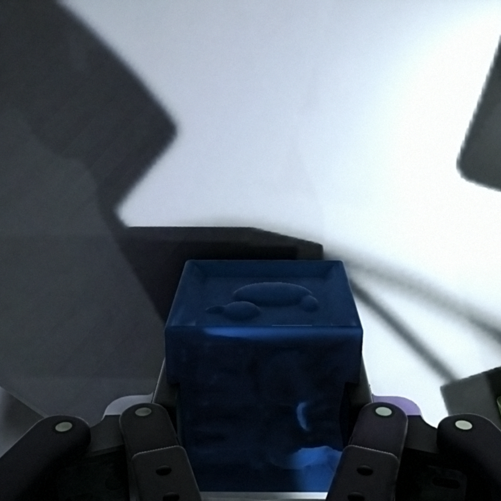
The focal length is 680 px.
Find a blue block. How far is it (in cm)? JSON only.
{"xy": [245, 429], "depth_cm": 19.6}
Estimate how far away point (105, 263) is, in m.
0.246
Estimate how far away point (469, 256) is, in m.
0.246
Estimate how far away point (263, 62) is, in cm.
22.3
